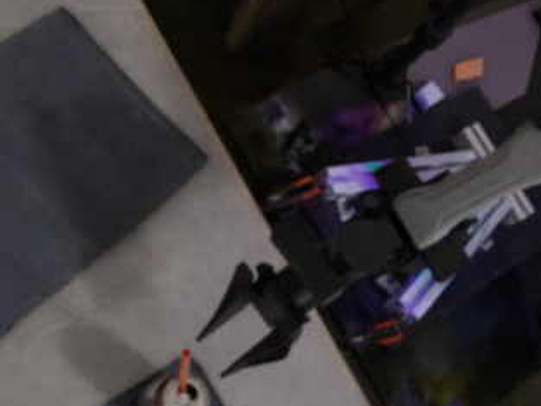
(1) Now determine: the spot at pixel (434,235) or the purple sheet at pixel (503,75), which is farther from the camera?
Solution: The purple sheet at pixel (503,75)
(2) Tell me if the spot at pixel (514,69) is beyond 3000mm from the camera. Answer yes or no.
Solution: No
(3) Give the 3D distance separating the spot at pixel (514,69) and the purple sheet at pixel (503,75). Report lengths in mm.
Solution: 32mm
